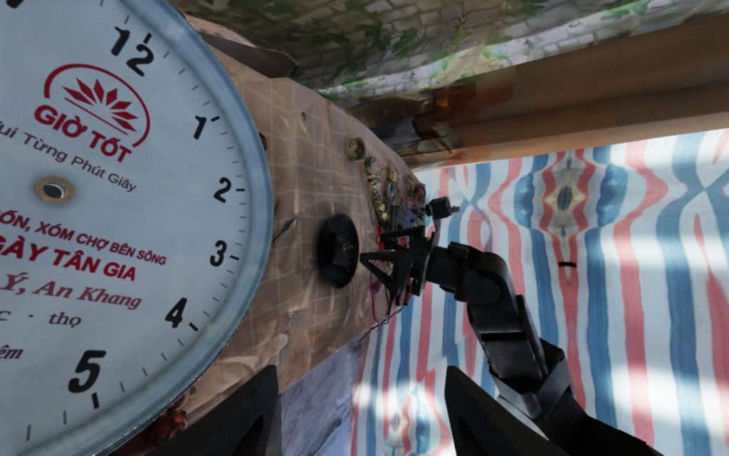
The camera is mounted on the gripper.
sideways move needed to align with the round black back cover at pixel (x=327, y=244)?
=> Left by 61 millimeters
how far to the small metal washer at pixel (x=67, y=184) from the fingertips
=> About 183 millimeters
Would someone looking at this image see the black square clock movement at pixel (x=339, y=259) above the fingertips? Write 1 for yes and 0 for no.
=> 1
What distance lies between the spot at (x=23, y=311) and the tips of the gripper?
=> About 169 millimeters
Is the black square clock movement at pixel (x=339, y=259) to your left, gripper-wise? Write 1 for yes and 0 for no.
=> 1
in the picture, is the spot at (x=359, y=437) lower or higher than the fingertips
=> Lower
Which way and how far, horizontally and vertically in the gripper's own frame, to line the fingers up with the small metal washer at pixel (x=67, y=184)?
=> Left by 159 millimeters and up by 62 millimeters
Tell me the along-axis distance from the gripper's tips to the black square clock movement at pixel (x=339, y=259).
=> About 350 millimeters
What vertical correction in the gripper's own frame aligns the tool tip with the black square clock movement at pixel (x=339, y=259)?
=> Down by 104 millimeters
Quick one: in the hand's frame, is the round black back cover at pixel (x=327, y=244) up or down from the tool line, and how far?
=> Down by 75 millimeters
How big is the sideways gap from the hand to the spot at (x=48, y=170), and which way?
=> Left by 164 millimeters
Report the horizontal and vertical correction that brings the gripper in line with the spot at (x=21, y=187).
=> Left by 167 millimeters and up by 62 millimeters
